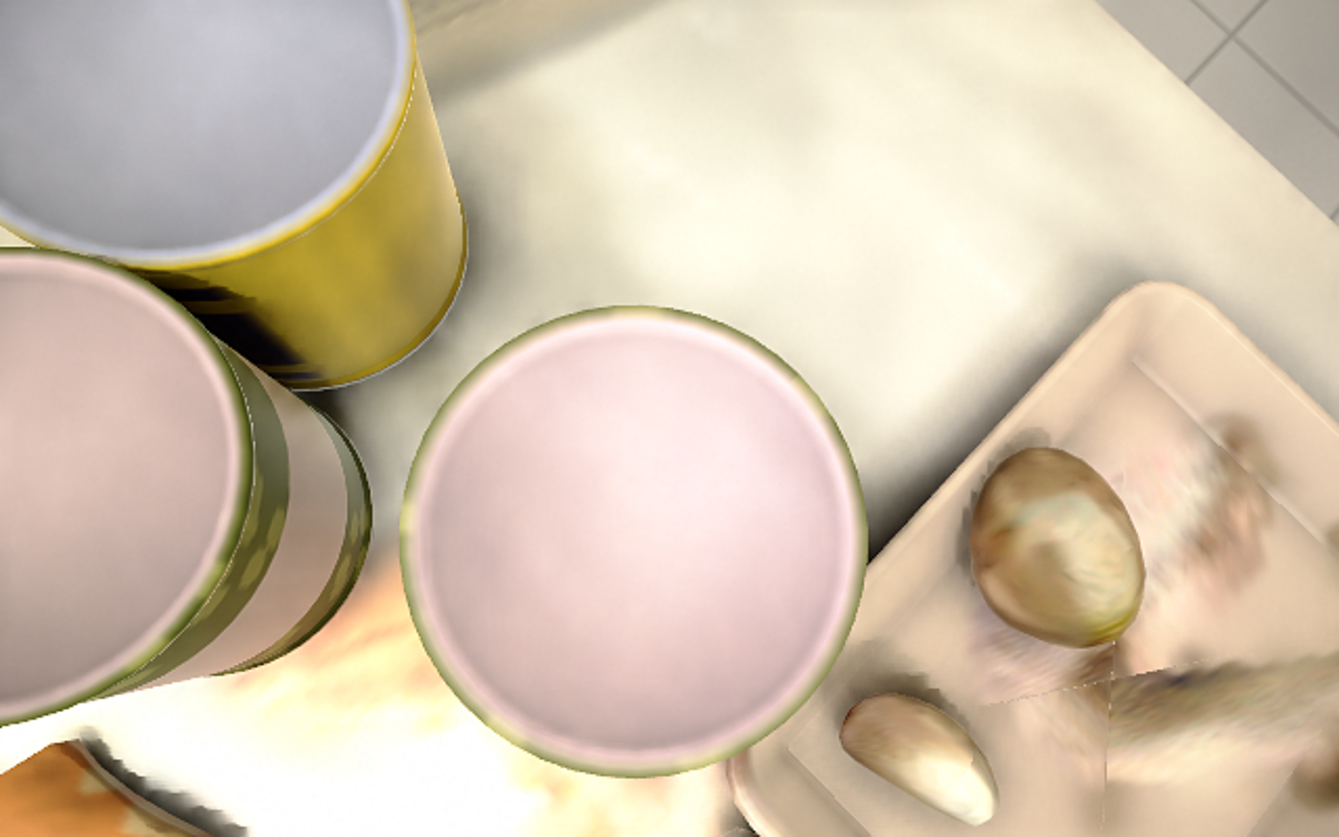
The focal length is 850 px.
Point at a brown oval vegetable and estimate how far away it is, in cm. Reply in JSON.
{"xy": [1078, 549], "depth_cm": 19.1}
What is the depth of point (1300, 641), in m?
0.225
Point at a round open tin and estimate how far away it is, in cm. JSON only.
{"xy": [672, 624], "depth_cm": 11.4}
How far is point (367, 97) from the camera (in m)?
0.144
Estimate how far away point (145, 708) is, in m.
0.193
